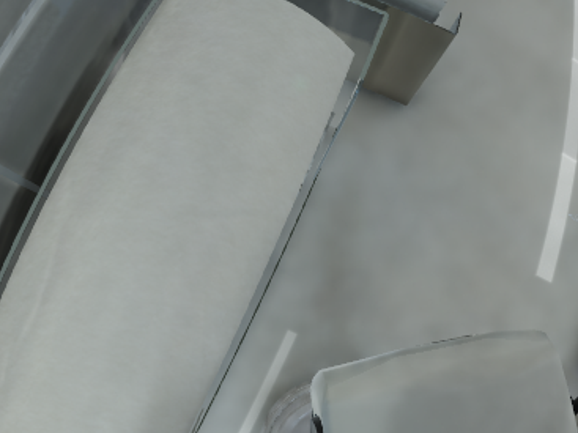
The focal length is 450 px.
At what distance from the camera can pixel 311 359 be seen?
32.6 cm

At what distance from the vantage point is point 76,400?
12.4 centimetres

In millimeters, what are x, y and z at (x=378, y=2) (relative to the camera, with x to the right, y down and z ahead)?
(61, -137, 264)

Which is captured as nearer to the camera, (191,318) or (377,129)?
(191,318)

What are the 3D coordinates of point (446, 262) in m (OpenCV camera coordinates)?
(0.129, 0.037, 0.349)

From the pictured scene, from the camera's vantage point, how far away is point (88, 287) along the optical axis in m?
0.131

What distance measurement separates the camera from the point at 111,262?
0.437ft

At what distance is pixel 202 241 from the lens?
5.61 inches

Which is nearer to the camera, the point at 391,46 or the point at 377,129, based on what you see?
the point at 391,46

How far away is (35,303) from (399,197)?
0.946 ft

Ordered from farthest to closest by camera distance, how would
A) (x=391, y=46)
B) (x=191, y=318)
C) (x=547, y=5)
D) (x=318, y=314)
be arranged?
(x=547, y=5) → (x=318, y=314) → (x=391, y=46) → (x=191, y=318)

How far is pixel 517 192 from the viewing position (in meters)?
0.366

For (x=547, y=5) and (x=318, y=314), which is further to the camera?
(x=547, y=5)

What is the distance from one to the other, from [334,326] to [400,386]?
24.4 cm

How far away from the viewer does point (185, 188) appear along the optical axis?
0.464ft

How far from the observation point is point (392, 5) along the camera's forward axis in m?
0.276

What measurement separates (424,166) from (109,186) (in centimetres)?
28.5

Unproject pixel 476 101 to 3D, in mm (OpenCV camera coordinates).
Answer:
(174, -104, 380)

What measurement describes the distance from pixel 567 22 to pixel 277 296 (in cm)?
44.1

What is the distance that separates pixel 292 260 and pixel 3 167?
21.9cm

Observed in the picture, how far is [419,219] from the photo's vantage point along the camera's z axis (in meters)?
0.354

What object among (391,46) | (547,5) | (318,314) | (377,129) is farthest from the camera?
(547,5)

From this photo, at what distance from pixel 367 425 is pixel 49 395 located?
3.98 inches
